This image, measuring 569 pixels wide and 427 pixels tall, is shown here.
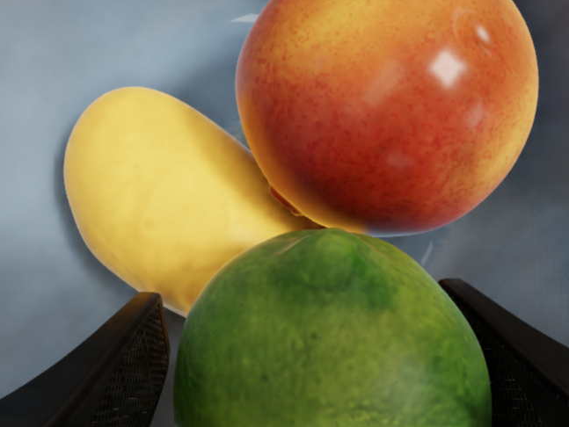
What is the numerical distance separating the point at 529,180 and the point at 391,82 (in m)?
0.086

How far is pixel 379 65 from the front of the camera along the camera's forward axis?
3.37 inches

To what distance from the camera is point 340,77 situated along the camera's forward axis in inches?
3.46

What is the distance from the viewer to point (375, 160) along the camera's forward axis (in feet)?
0.302

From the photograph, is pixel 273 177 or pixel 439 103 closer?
pixel 439 103

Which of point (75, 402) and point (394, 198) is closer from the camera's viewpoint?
point (75, 402)

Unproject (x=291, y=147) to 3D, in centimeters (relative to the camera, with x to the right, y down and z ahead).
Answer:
(0.2, -1.5, 10.0)

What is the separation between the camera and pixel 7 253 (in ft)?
0.442

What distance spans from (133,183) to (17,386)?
0.208 feet

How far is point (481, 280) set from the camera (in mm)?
155

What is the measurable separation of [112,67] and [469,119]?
0.408 feet

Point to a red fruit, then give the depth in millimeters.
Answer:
[333, 138], 93 millimeters

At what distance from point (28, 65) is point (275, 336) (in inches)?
4.65

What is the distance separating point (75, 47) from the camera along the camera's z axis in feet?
0.473

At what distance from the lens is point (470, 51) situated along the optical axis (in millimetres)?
86

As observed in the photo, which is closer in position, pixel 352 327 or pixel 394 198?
pixel 352 327

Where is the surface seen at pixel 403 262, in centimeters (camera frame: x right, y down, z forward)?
(2.3, 0.9, 8.3)

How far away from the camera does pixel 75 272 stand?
0.506 feet
